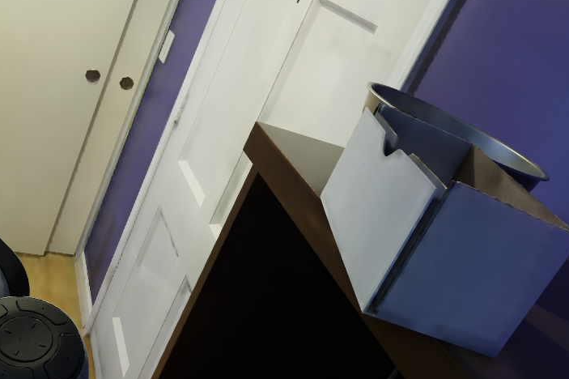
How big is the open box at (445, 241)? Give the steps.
True span ≈ 15.6 cm
Opposite edges: (327, 181), (543, 292)
Span in the image = √((543 − 327)² + (292 − 181)²) = 243 px
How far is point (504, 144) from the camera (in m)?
0.60
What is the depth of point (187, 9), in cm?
213.3
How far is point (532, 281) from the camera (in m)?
0.29
